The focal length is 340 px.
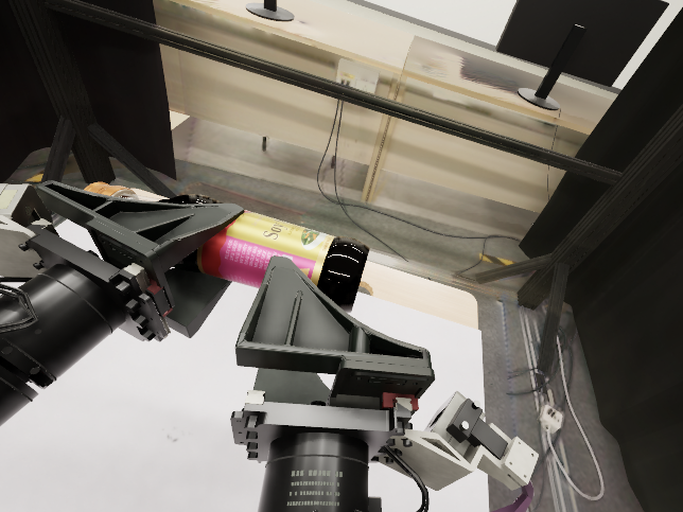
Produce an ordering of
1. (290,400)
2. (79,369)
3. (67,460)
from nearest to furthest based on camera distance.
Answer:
(290,400) < (67,460) < (79,369)

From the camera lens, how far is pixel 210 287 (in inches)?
12.40

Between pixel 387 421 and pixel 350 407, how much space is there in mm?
22

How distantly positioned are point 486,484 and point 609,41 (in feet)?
5.460

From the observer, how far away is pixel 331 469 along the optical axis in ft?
0.584

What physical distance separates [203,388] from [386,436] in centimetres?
40.0

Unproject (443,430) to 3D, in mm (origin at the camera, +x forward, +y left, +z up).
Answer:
(214, -67, -109)

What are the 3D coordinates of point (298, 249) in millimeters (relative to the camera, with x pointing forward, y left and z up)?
(275, 29, 5)

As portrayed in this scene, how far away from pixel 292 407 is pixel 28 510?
421 mm

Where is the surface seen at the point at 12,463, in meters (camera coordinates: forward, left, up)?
(0.443, 0.357, -0.229)

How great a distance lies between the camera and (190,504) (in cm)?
43.4

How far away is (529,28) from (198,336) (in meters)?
1.590

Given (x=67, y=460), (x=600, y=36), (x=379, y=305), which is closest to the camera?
(x=67, y=460)

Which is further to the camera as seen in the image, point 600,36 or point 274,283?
point 600,36

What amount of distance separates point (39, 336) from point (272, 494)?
15.9cm

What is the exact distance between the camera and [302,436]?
7.42 inches

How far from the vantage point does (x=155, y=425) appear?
482 mm

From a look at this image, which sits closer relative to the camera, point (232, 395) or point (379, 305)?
point (232, 395)

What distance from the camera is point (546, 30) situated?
1.245 meters

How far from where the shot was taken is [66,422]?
0.474m

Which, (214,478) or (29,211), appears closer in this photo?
(29,211)

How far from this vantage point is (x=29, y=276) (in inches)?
11.28

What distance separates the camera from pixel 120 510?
0.425 m
